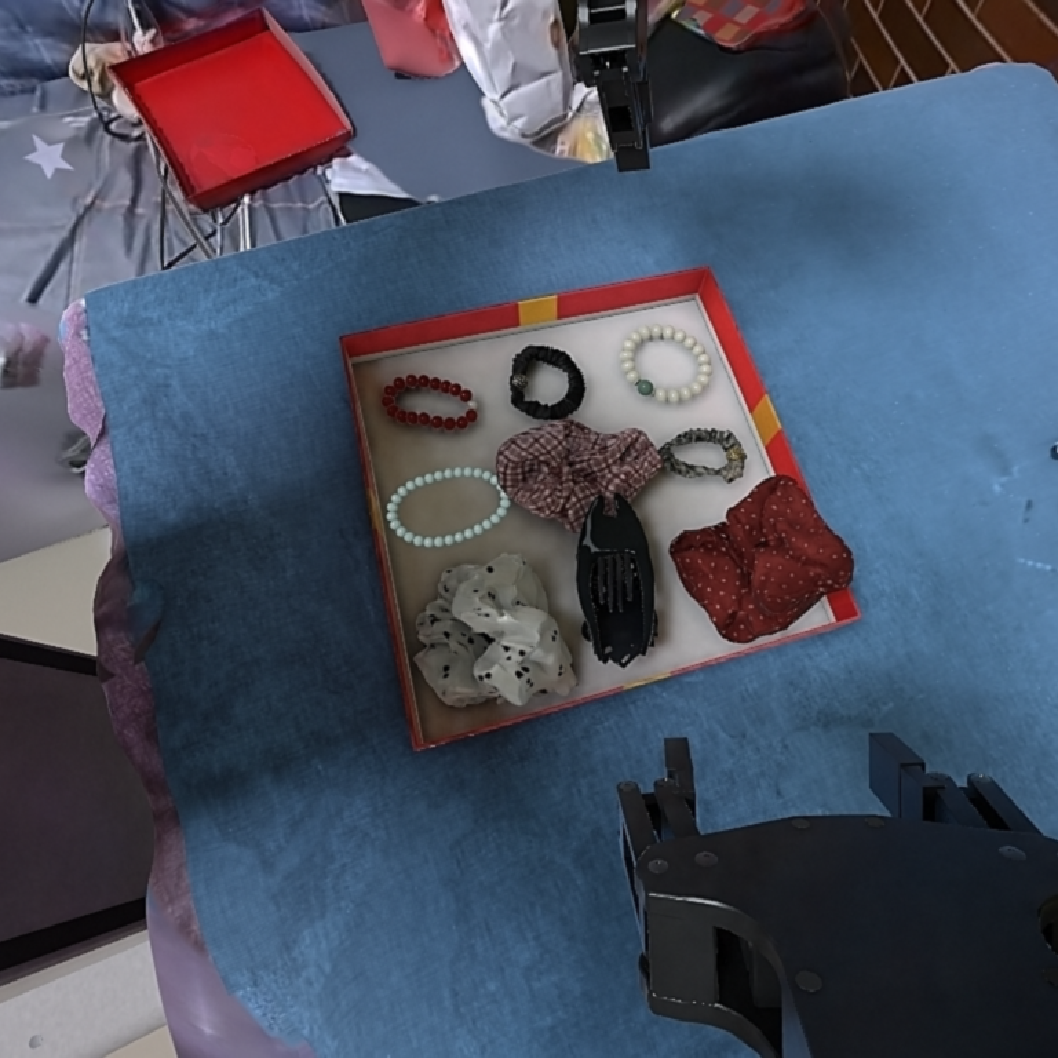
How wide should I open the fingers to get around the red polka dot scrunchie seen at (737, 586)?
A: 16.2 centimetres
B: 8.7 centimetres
B
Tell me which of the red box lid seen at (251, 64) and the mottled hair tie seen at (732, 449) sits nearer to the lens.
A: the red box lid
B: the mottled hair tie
B
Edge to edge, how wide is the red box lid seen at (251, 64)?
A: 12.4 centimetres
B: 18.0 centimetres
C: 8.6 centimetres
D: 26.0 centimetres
D
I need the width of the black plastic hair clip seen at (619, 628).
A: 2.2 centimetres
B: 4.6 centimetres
B
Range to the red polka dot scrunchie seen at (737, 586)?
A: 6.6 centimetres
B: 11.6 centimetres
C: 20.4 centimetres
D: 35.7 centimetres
D
